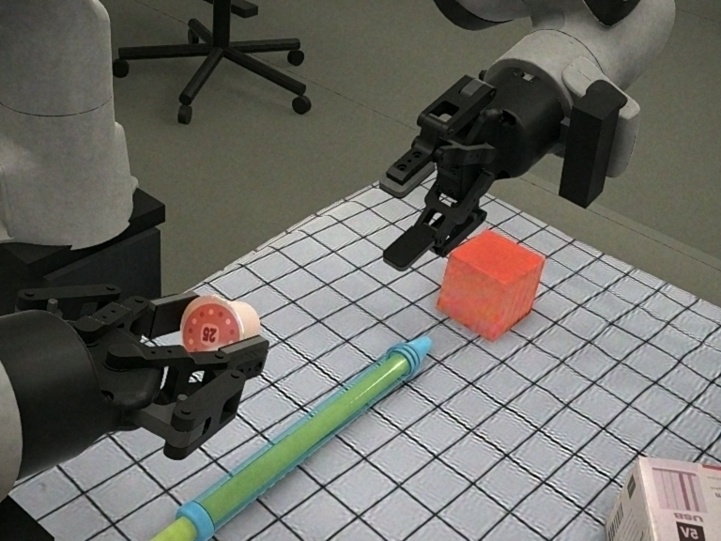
Input: point (671, 522) or the orange red cube at pixel (477, 281) nearer to camera
Answer in JSON.
Output: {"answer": "point (671, 522)"}
Input: How far is the orange red cube at pixel (477, 281) away from point (671, 522) (cm)? Answer in JSON.
Output: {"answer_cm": 31.9}
Input: Estimate, in the real 3D scene, the distance from point (262, 341) to point (35, 272). (Unit: cm) Answer in JSON.
Output: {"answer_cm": 45.6}
Input: Let me know the depth of point (262, 341). (Unit: cm) Answer in JSON.
Output: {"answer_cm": 52.4}
